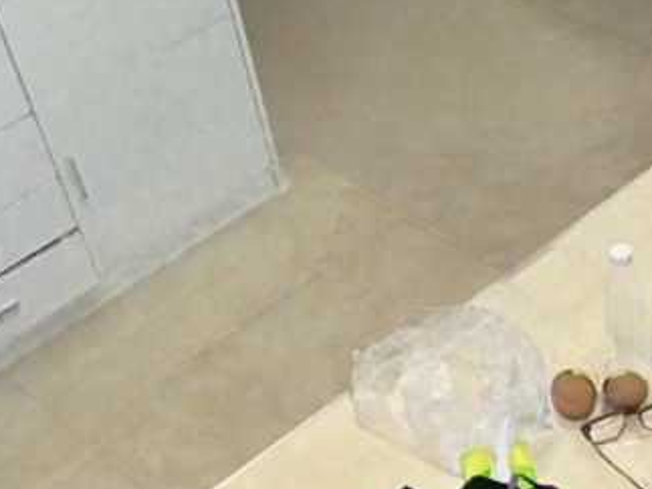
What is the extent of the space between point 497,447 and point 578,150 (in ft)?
4.89

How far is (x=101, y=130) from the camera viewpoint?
2809mm

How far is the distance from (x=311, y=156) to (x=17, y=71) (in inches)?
31.92

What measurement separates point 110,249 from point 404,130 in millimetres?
753

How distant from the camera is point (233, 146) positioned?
3.03 metres

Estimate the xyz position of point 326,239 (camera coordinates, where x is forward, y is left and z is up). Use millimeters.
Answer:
(3019, -1, 10)

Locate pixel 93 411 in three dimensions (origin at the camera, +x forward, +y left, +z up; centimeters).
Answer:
(274.4, 43.5, -31.5)

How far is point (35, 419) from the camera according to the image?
108.62 inches

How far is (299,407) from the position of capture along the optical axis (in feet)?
8.67

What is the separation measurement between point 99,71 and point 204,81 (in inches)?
9.64

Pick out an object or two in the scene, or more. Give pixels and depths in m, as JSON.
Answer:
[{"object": "translucent plastic bag", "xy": [416, 395], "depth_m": 1.872}, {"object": "empty water bottle", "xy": [622, 320], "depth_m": 1.822}]

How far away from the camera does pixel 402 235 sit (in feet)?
9.78

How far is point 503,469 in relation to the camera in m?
1.66

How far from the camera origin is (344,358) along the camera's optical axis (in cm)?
272.0

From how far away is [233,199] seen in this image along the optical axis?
3113 millimetres
